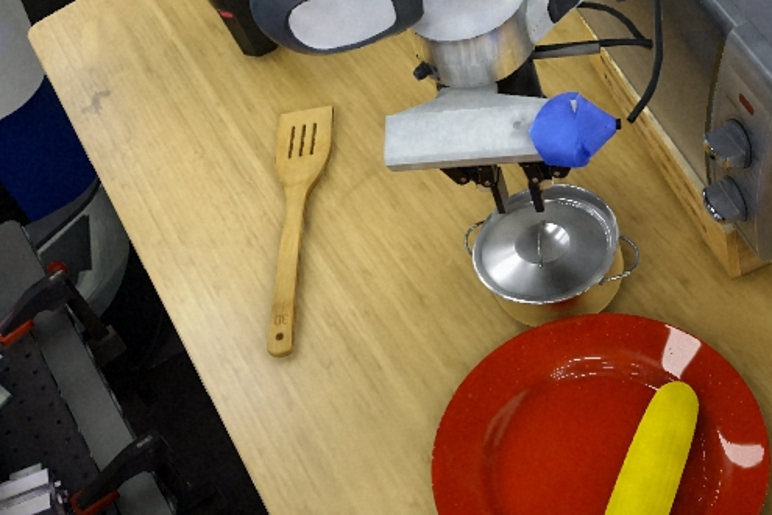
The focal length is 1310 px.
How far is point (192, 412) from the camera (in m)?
2.207
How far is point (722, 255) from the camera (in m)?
1.084
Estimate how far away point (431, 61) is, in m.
0.905
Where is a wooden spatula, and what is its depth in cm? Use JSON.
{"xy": [306, 159], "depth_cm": 132.0}
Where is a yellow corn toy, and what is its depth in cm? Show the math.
Pixel: (674, 426)
Edges: (631, 443), (684, 463)
Size in pixels = sqrt((684 - 631)**2 + (463 - 443)**2) = 57 px
Real size ~ 4.1 cm
Distance = focal length * real size / size in pixels = 1310 * 4.1 / 57 = 94.2 cm
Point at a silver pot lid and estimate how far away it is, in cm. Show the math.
Pixel: (585, 236)
Edges: (472, 249), (614, 249)
Size in pixels = 614 - 472 = 142 px
Real size ~ 11.9 cm
Distance = focal length * real size / size in pixels = 1310 * 11.9 / 142 = 109.8 cm
